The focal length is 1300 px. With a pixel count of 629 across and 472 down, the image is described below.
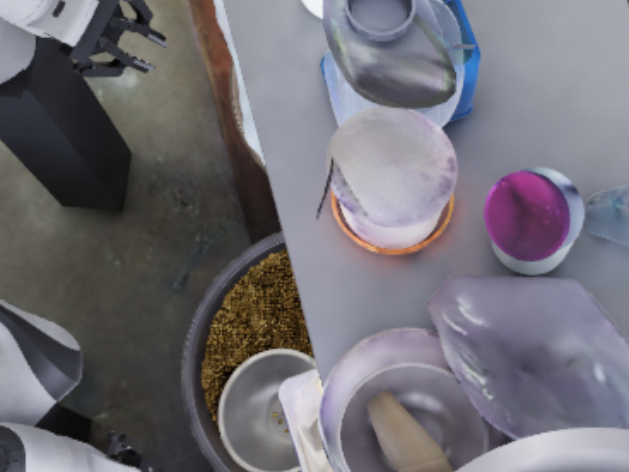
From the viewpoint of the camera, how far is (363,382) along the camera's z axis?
4.995 ft

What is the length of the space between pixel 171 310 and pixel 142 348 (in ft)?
0.339

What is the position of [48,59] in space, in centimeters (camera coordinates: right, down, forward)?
(-46.8, -31.2, 231.0)

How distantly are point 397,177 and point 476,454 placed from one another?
33.4cm

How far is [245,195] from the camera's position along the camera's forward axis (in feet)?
9.290

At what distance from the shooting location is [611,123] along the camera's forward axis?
1.665 meters

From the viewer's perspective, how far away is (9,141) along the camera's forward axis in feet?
8.299

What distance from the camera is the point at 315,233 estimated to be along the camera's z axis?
165.3 centimetres

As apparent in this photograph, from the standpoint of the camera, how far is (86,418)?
9.283 feet

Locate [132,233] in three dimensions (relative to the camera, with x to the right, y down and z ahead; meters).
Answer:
(-0.412, -0.006, 2.978)

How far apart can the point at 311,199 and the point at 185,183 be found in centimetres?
136.8

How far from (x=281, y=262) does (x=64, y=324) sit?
0.601 m

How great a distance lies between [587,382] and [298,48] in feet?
1.908

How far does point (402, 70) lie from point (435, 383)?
0.374m

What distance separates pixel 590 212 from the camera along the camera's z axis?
1.599 metres

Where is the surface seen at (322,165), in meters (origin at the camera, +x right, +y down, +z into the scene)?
(0.010, -0.091, 1.675)

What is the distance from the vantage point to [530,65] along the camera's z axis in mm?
1691

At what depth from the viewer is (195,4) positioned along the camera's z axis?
2947 mm
